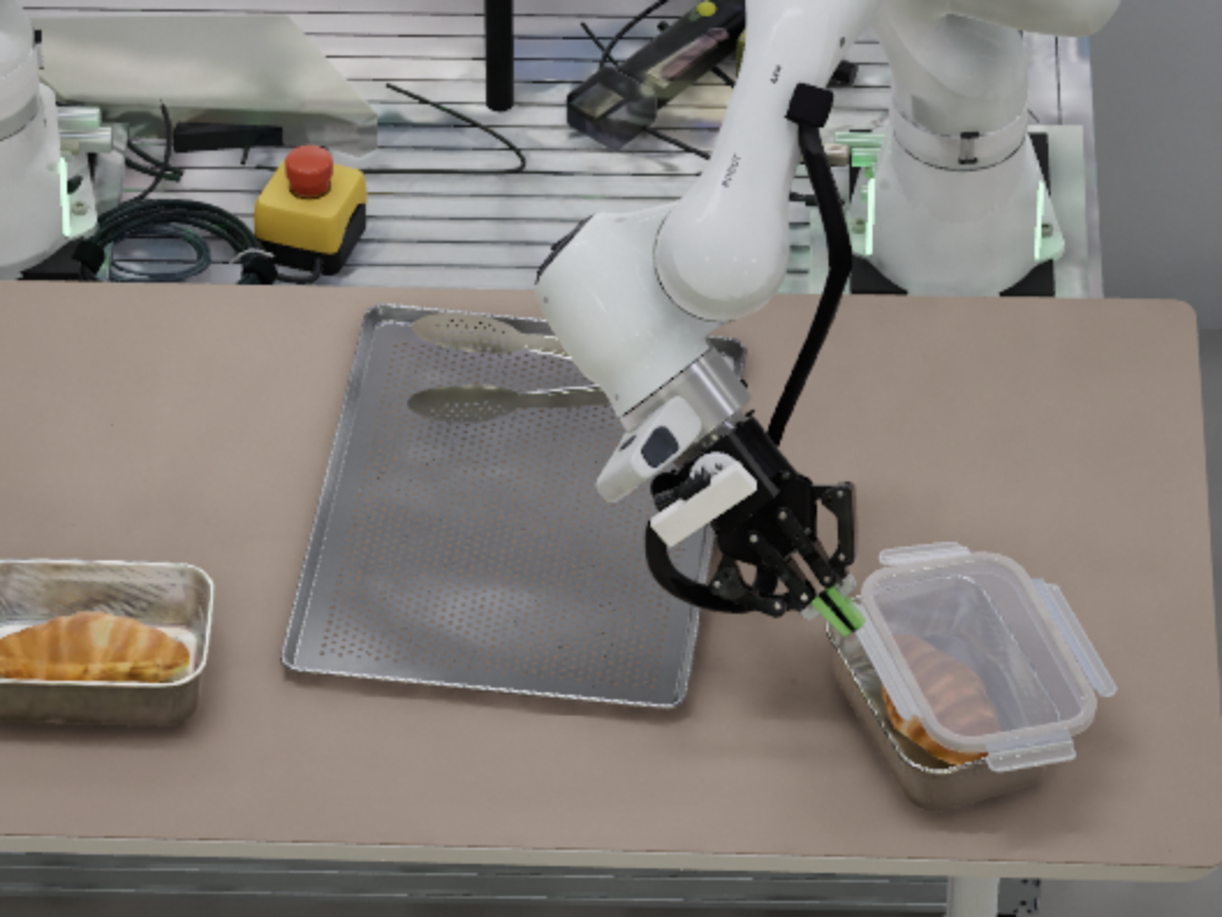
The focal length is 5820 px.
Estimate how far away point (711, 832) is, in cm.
427.1
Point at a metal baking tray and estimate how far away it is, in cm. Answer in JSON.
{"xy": [376, 348], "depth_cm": 464.9}
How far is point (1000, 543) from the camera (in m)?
4.49
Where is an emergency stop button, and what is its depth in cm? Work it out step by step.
Location: (320, 211)
Edges: (280, 266), (340, 164)
Size in pixels = √((340 − 280)² + (266 − 164)²) = 118 px
Physical size ≈ 10.0 cm
Distance = focal length × physical size / size in pixels = 5820 × 10.0 / 118 = 493.2 cm
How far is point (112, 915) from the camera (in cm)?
532.5
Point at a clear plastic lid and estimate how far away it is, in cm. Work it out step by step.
Location: (933, 635)
Edges: (863, 586), (1092, 719)
Size in pixels = √((1092 − 863)² + (719 − 586)²) = 265 px
Physical size ≈ 20.5 cm
Distance = focal length × physical size / size in pixels = 5820 × 20.5 / 265 = 450.2 cm
